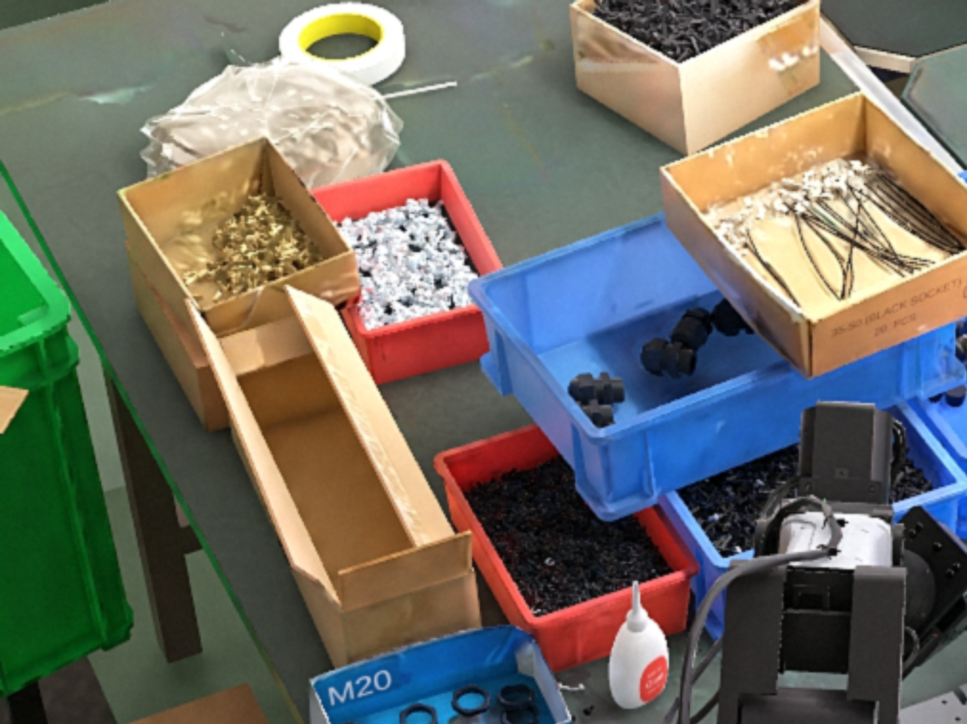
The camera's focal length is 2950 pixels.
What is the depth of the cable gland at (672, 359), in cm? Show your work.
True span ≈ 4.2 cm
Edges: (640, 352), (695, 364)
Span in pixels = √((695 − 640)² + (364 − 352)²) = 56 px
Depth = focal length × true span ÷ span in pixels = 2950 × 4.2 ÷ 56 = 221.2 cm
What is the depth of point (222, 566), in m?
2.174
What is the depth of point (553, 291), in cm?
217.6
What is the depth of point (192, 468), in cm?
225.6
